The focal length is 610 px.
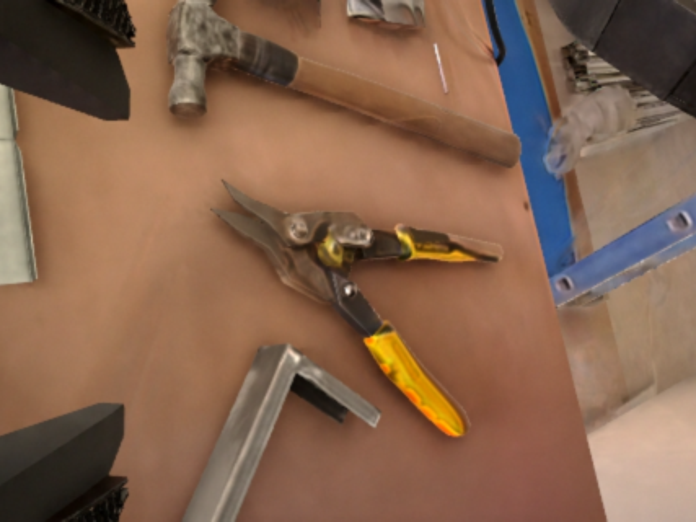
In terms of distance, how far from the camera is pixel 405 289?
1.452 feet

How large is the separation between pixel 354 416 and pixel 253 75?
0.752 feet

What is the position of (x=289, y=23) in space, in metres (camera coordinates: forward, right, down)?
(0.420, -0.041, -0.164)

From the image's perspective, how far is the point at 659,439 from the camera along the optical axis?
1.549m

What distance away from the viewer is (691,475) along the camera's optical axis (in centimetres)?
129.5

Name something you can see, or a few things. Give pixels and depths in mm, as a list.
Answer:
- black power cable (501, 51): 537 mm
- yellow handled tin snips (313, 240): 378 mm

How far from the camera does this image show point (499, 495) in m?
0.465

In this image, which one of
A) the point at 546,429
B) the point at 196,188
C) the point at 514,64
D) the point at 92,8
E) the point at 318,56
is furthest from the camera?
the point at 514,64

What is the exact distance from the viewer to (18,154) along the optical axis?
29.4 cm

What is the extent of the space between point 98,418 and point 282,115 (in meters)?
0.282

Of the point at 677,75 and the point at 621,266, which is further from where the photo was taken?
the point at 621,266

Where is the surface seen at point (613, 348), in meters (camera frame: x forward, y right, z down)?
(1.853, 0.804, 0.264)

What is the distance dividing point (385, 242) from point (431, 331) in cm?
8.1

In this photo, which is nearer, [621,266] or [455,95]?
[455,95]

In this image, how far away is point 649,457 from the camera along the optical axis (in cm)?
144.4

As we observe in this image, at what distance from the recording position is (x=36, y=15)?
121 mm

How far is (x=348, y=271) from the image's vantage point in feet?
1.310

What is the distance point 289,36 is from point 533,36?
5.483 ft
